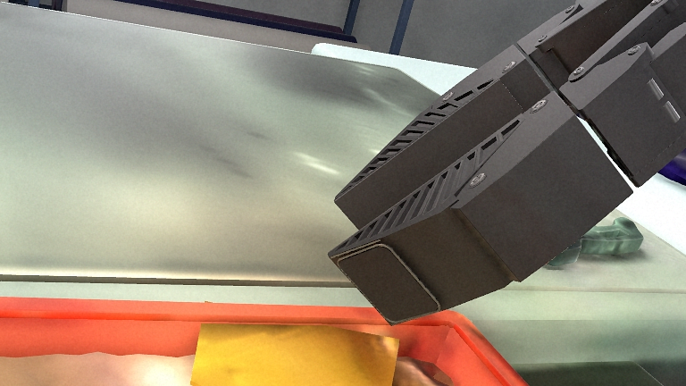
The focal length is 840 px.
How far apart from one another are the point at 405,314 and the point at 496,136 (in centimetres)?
5.3

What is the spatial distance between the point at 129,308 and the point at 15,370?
4.4 centimetres

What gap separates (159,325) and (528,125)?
0.514 ft

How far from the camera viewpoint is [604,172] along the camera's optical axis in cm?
19.5

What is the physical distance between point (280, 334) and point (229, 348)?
0.080ft

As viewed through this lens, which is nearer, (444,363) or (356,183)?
(356,183)

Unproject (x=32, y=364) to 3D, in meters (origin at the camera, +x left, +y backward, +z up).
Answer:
(0.100, -0.270, -0.055)

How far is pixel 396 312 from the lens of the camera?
228 mm

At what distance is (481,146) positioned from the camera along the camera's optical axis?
0.217 metres

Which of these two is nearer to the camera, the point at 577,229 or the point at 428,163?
the point at 577,229

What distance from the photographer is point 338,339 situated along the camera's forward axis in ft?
1.043

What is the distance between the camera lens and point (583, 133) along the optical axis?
0.193m

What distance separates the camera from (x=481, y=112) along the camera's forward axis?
0.847ft

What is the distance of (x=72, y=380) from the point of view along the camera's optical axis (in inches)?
10.38

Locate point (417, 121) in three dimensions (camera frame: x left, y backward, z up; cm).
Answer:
(-2.5, -28.1, 2.4)

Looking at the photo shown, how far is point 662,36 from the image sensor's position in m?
0.208

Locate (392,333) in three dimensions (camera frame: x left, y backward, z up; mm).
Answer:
(-20, -339, -57)

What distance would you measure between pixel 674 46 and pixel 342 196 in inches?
4.44

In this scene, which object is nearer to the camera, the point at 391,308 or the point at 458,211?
the point at 458,211

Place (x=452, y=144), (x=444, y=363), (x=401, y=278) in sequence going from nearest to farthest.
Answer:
(x=401, y=278), (x=452, y=144), (x=444, y=363)

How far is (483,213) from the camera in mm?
195

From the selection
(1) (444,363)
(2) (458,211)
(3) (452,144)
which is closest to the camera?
(2) (458,211)
